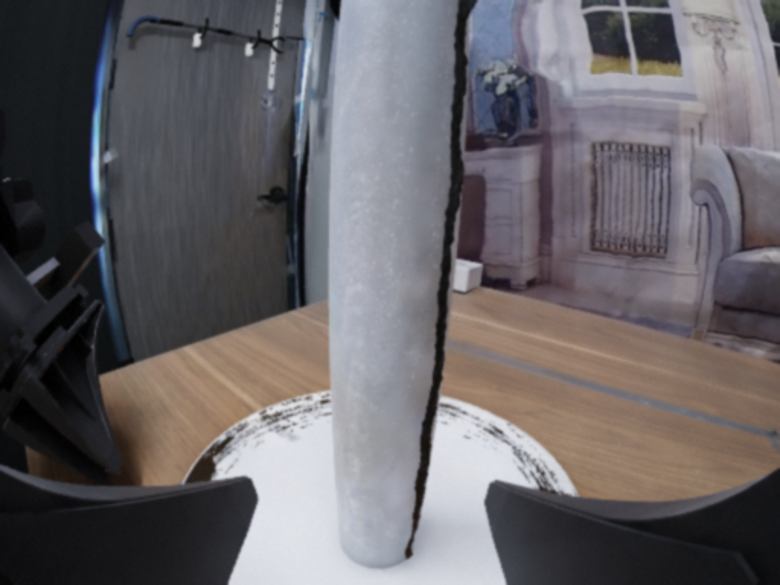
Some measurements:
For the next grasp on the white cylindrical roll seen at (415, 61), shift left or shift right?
It's right for the white cylindrical roll seen at (415, 61).
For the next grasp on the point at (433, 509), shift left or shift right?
It's right for the point at (433, 509).
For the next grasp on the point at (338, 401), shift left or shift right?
It's left for the point at (338, 401).
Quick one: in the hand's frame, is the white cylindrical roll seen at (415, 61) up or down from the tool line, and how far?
For the arm to point straight at the white cylindrical roll seen at (415, 61), its up/down shift in the end effector's frame is 0.124 m up.
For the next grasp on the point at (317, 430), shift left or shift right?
It's left for the point at (317, 430).
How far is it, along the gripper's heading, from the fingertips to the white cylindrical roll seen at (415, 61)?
0.035 m forward.
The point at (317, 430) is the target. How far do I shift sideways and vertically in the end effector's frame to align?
Aligning the claw with the point at (317, 430) in the end effector's frame takes 0.052 m left and 0.108 m down.
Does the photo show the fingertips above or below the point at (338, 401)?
The fingertips appear below the point at (338, 401) in the photo.
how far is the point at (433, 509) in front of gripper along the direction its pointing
Roughly 0.072 m.
